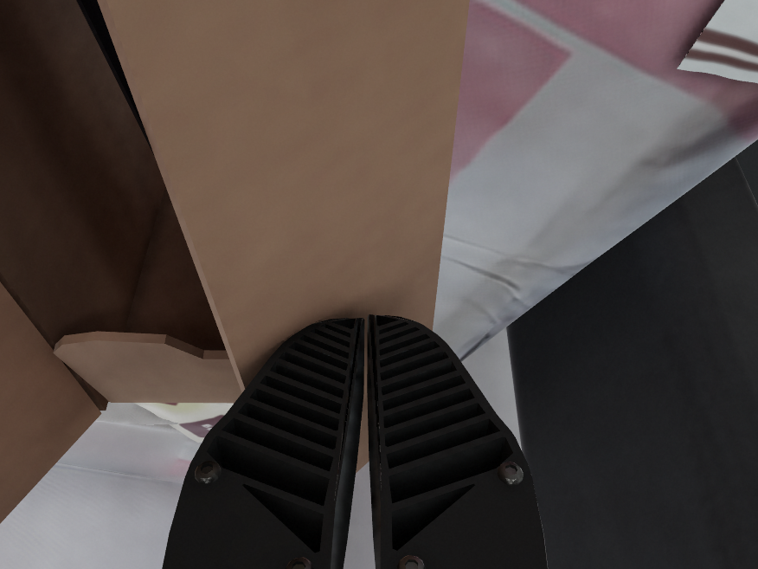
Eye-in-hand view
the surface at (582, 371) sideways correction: Right: 5 inches
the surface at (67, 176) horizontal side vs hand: Left
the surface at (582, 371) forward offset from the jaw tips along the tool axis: 8 inches
